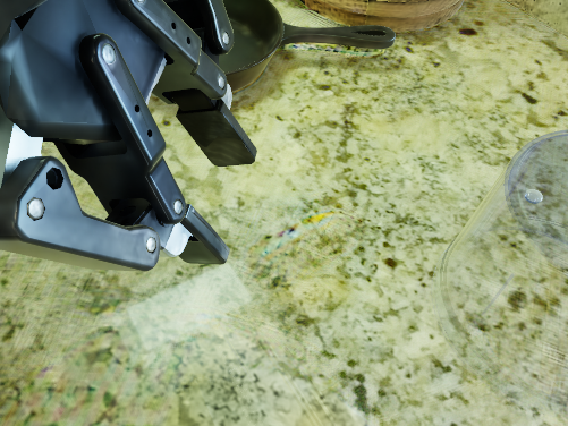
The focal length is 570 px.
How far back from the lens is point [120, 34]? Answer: 16.8 centimeters
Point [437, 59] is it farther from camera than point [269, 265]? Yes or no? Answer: yes
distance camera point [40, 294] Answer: 34.2 centimeters
